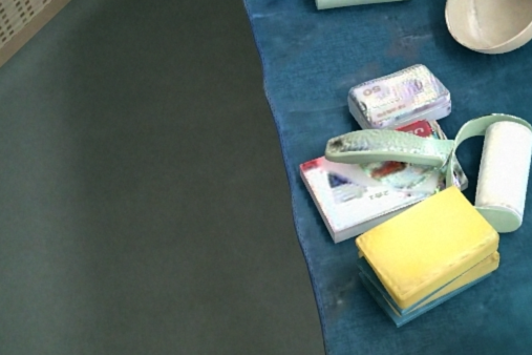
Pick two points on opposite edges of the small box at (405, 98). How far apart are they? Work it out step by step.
Real span ~ 9.4 cm
Opposite edges: (353, 116), (444, 86)
Span in the image = sqrt((444 - 353)**2 + (116 - 86)**2) = 96 px
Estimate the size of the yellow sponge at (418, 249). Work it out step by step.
Real span ~ 11.0 cm
Opposite edges: (371, 282), (476, 209)
Span in the image = sqrt((476 - 371)**2 + (282 - 209)**2) = 128 px
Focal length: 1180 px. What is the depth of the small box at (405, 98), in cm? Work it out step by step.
Distance = focal length * real span / span in the image = 1180 * 9.4 / 96 = 115.5 cm
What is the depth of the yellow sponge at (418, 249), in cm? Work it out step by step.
Distance = focal length * real span / span in the image = 1180 * 11.0 / 128 = 101.4 cm
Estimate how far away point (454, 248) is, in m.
0.996
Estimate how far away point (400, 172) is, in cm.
110.4
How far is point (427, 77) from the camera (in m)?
1.160
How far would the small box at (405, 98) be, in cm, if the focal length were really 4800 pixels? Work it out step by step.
Distance = focal length * real span / span in the image = 4800 * 9.4 / 96 = 470.0 cm
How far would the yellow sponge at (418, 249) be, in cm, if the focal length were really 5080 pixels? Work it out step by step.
Distance = focal length * real span / span in the image = 5080 * 11.0 / 128 = 436.6 cm
